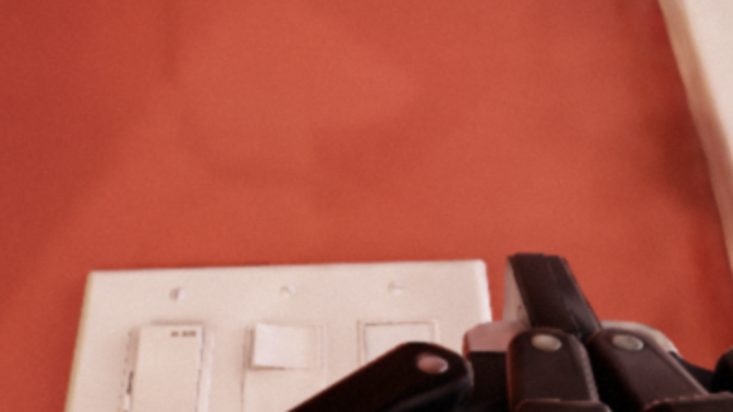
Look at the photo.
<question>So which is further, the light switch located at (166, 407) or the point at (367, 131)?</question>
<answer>point at (367, 131)</answer>
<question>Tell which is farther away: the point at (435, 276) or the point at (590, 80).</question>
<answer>point at (590, 80)</answer>
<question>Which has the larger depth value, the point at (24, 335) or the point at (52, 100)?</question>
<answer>point at (52, 100)</answer>
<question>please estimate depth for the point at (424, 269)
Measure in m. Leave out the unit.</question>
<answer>0.348</answer>
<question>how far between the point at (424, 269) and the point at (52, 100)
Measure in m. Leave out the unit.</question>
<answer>0.208</answer>
